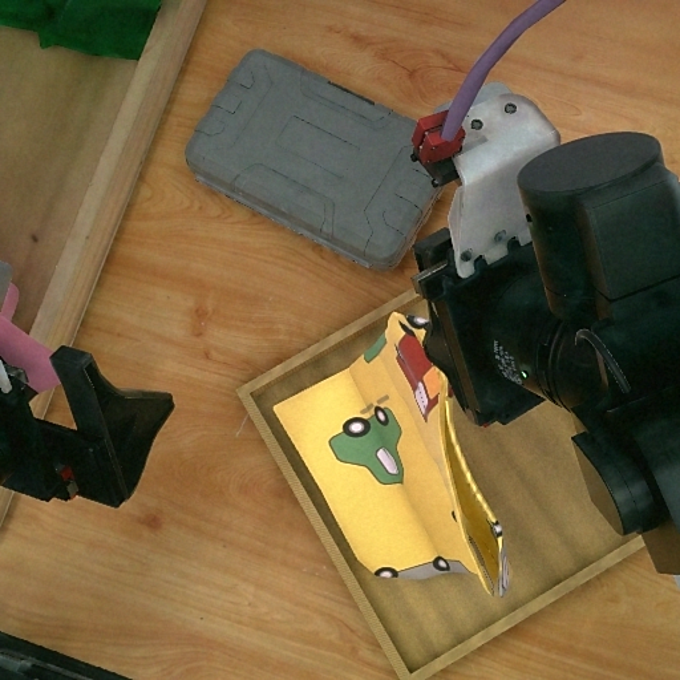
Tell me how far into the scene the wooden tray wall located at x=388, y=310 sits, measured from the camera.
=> The camera is 91.4 centimetres from the wooden tray wall located at x=388, y=310.
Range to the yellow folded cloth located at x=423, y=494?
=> The yellow folded cloth located at x=423, y=494 sits about 83.6 centimetres away.
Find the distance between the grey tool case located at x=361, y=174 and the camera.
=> The depth is 92.4 centimetres.
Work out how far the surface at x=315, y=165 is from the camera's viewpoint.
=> Roughly 92.8 centimetres.
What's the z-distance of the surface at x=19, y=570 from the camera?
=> Somewhere near 90.2 centimetres.
